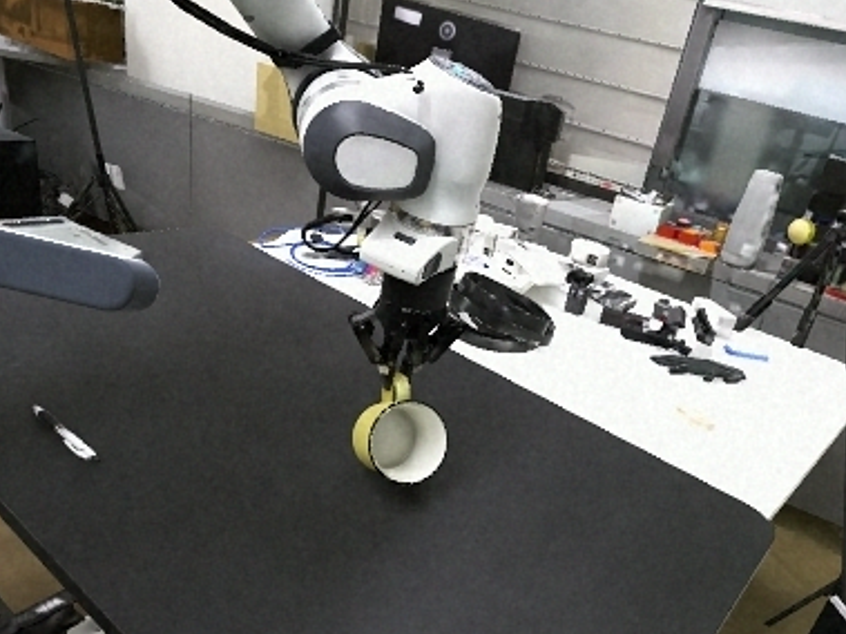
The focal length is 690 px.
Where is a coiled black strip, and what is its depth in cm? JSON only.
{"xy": [536, 322], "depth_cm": 131.8}
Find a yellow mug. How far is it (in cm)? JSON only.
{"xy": [420, 436], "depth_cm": 85.2}
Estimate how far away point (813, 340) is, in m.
2.02
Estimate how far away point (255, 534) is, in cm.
71.1
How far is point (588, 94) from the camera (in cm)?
241.1
